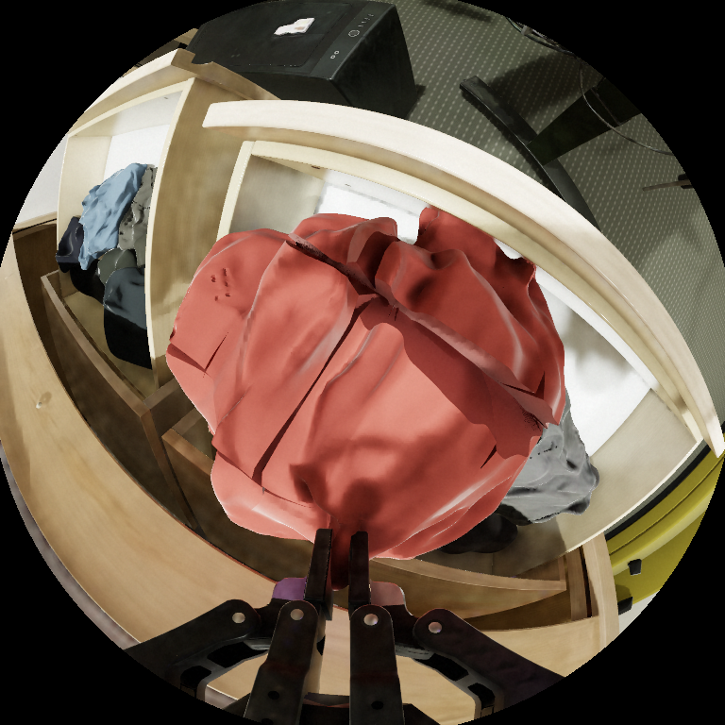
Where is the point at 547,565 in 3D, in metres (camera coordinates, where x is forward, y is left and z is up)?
(0.271, -0.331, -0.363)

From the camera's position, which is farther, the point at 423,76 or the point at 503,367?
the point at 423,76

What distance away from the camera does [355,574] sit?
2.72 inches

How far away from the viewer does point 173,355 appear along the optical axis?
127 mm

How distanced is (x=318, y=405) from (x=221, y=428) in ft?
0.163

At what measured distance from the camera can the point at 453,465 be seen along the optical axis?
0.086 meters

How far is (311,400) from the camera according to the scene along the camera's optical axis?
0.106 meters

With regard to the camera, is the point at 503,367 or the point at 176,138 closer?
the point at 503,367

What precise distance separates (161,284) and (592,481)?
0.610 meters

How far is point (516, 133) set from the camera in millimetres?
431

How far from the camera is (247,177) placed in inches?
5.76

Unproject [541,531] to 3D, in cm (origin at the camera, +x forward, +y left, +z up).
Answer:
(32.5, -33.2, -31.3)

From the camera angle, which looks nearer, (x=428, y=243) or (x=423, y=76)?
(x=428, y=243)

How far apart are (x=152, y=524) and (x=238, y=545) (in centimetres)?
36.9

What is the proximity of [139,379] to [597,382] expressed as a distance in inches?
29.15

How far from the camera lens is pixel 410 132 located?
0.081m

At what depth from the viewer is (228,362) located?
13.1cm

